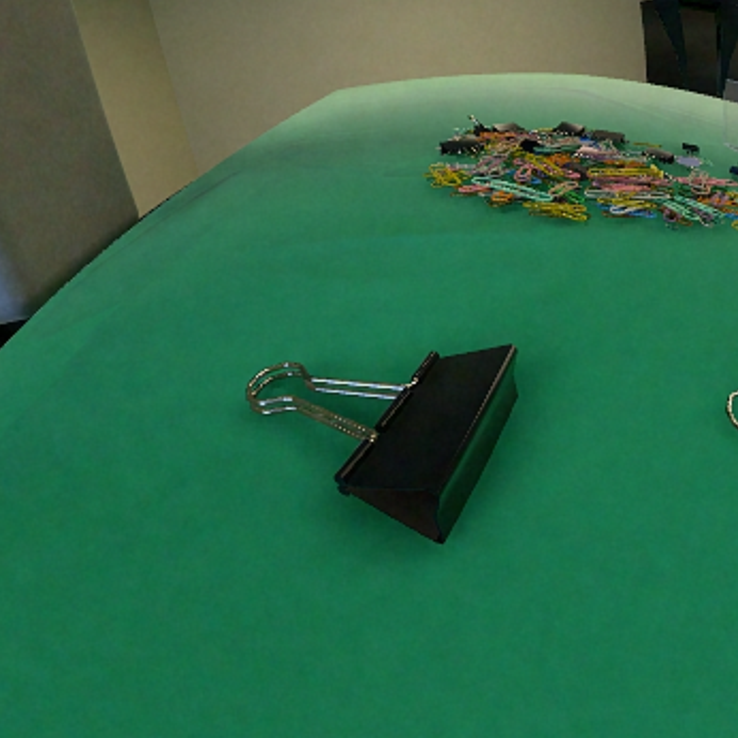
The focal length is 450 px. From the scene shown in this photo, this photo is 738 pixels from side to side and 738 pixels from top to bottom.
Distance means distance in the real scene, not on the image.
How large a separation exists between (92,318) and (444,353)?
14.1 cm

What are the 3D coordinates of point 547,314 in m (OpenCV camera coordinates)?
(0.048, -0.015, 0.116)

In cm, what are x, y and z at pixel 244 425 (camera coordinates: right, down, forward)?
(-2.7, 1.3, 9.6)

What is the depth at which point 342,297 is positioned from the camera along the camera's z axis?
0.138 metres

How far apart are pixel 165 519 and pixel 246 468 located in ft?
0.063

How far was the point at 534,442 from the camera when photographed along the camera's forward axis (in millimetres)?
82

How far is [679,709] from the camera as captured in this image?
3.9cm

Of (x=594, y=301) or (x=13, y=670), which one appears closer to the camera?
(x=13, y=670)

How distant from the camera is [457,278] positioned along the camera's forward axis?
0.453 ft

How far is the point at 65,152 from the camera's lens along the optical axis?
0.788 feet

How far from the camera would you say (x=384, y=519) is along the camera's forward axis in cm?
7.3

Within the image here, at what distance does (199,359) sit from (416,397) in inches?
2.66

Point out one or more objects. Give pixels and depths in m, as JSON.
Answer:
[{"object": "large black binder clip", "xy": [389, 474], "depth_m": 0.068}]

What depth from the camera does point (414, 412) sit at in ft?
0.265

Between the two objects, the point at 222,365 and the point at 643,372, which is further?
the point at 222,365

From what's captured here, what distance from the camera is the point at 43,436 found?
101mm

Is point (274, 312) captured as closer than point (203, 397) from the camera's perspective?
No

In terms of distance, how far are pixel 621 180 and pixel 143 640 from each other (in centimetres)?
25.0
